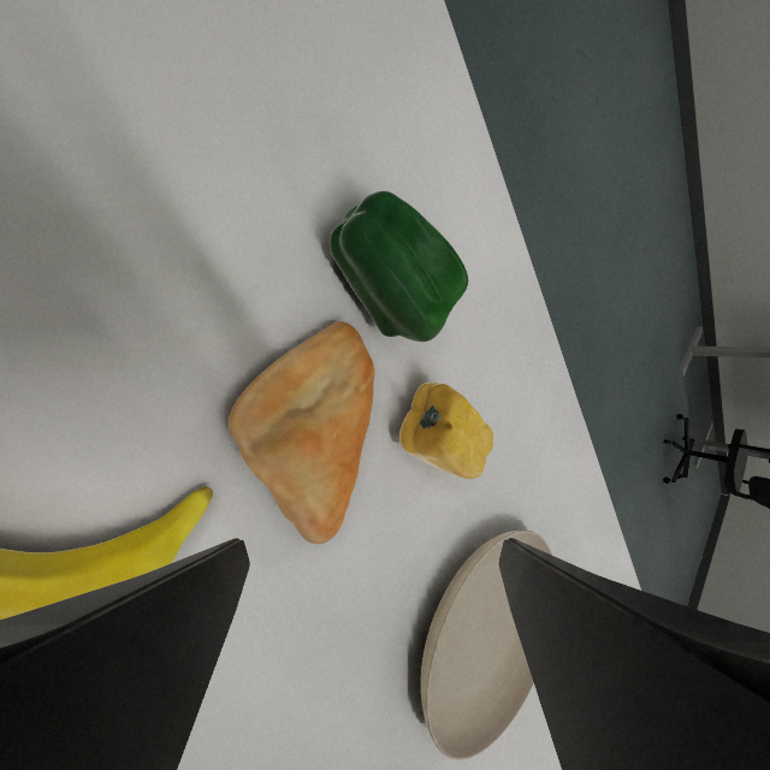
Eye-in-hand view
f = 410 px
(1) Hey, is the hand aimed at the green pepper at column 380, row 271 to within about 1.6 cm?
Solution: No
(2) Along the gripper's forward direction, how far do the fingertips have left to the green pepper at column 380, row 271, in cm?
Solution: Approx. 16.4 cm
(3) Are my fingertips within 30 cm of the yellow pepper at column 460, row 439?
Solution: Yes
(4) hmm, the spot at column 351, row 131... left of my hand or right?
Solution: Left
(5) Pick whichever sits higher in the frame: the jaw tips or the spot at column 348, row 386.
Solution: The spot at column 348, row 386
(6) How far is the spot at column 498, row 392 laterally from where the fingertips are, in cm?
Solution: 12.2 cm right
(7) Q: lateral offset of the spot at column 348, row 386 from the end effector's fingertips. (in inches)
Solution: 0.8 in left
